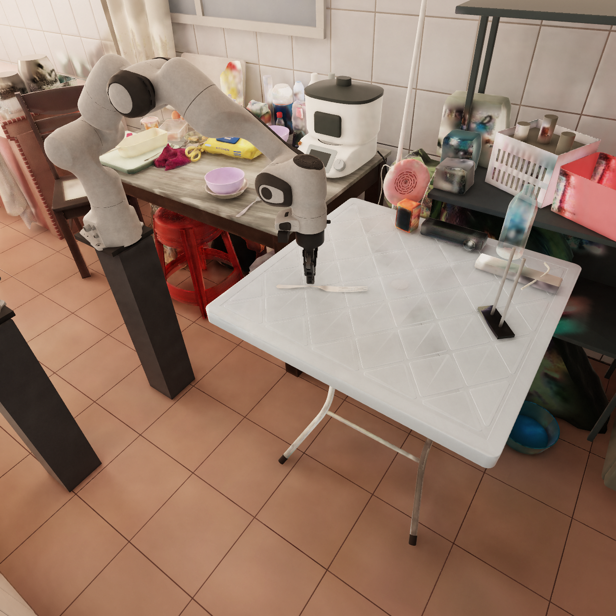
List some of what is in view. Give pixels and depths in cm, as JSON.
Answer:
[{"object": "stand", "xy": [501, 327], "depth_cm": 117.2}, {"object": "silver rectangular bar", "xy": [553, 287], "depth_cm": 127.3}, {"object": "long black box", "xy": [440, 232], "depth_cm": 148.2}, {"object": "grey box", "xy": [460, 172], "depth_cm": 149.8}, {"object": "white lidded container", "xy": [346, 107], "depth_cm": 172.2}]

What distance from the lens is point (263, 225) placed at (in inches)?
62.99

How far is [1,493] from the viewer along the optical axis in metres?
1.697

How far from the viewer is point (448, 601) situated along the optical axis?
1.389 metres

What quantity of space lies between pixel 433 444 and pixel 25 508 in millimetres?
1513

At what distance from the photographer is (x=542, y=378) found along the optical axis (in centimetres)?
179.6

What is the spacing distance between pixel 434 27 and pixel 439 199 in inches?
26.86

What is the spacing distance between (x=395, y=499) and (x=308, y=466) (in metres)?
0.334

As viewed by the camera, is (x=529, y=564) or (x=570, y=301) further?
(x=570, y=301)

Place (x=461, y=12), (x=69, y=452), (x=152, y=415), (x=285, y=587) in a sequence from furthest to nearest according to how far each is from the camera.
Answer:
(x=152, y=415)
(x=69, y=452)
(x=285, y=587)
(x=461, y=12)

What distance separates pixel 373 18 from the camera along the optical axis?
5.911 ft

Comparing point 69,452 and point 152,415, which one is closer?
point 69,452

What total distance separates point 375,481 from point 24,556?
1.210 meters

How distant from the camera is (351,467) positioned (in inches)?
68.03

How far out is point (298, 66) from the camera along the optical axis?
210.8cm

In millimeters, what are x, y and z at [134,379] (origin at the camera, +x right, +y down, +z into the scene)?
(-783, 325, 2085)

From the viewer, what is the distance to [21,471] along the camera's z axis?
1760 mm

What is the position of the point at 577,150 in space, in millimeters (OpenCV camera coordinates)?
(806, -472, 1383)
